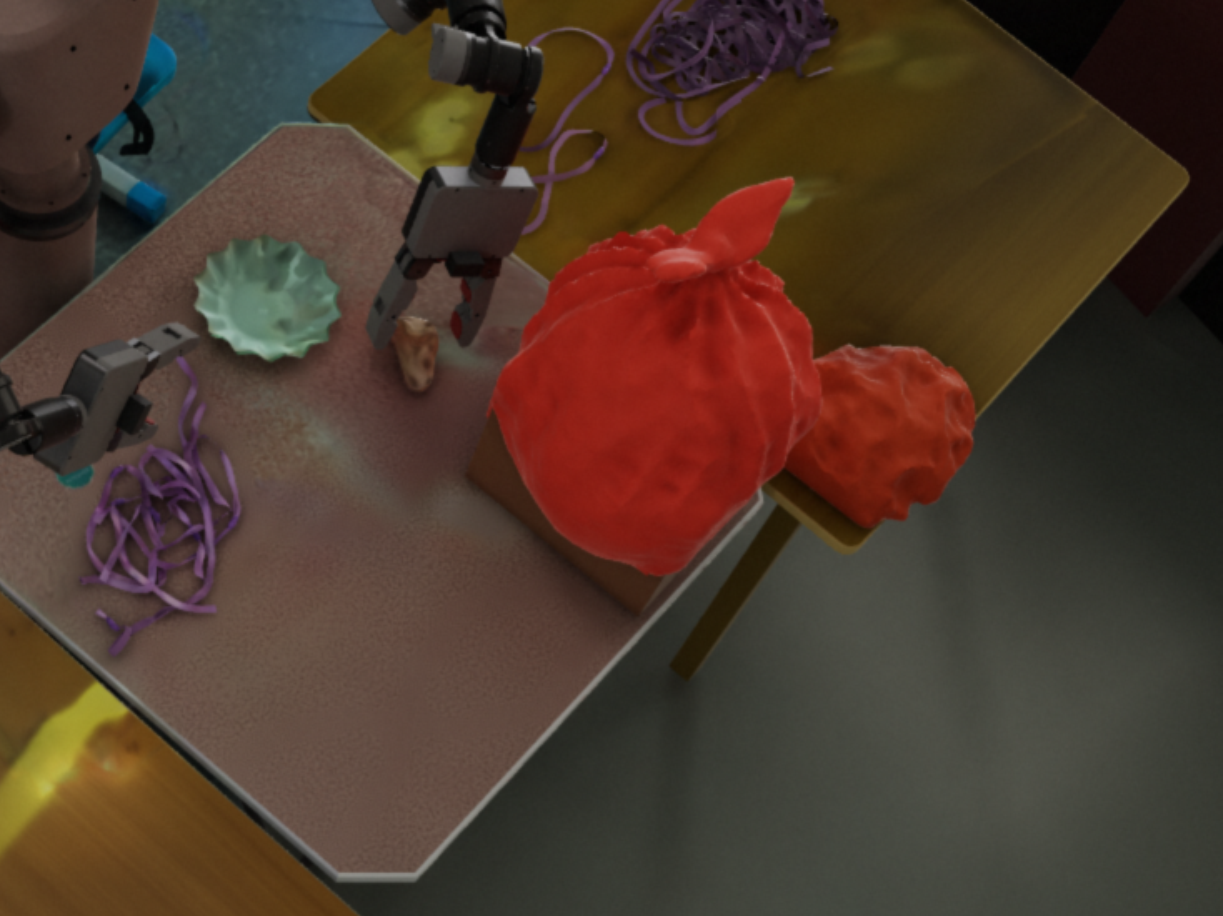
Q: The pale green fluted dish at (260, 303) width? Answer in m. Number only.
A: 0.19
